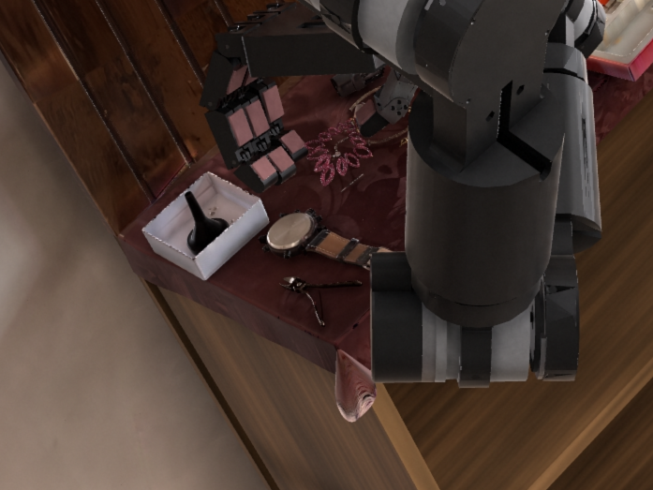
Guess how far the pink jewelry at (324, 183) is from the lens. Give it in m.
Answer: 2.21 metres
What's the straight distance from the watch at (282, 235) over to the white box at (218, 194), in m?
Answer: 0.13 metres
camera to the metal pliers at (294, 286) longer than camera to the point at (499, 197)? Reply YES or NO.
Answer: YES
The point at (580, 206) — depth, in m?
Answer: 1.85 metres
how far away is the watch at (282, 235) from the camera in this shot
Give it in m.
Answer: 2.19 metres
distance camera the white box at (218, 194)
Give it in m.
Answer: 2.29 metres
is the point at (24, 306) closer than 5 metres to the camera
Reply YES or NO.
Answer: YES
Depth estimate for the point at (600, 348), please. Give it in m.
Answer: 2.43 metres
